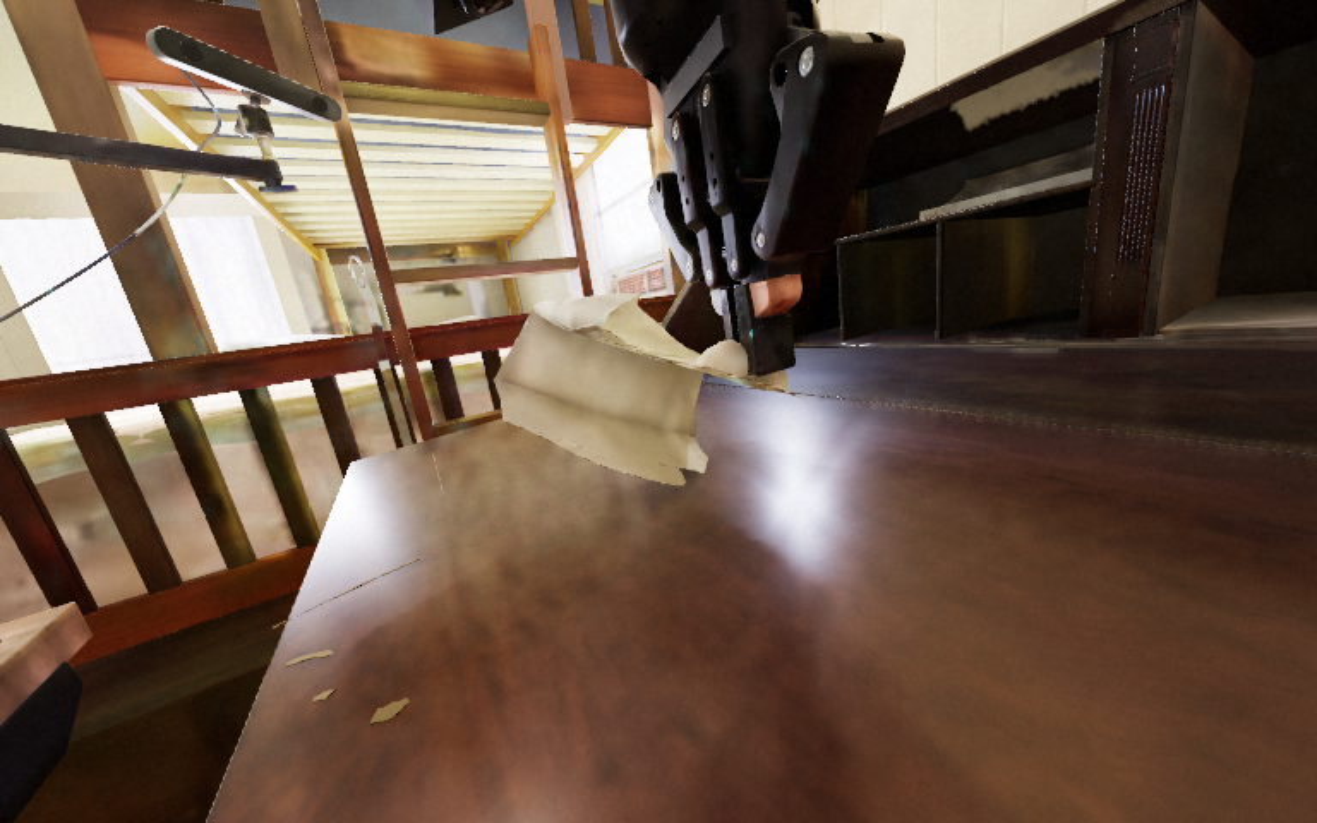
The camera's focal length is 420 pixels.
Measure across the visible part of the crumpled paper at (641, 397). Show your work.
Physical size ≈ 6.7 cm
Edges: (607, 467), (672, 337)
Apparent size = sqrt((672 - 607)^2 + (467 - 337)^2) = 145 px
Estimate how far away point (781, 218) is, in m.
0.132
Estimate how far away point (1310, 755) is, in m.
0.073
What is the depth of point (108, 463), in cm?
66.3
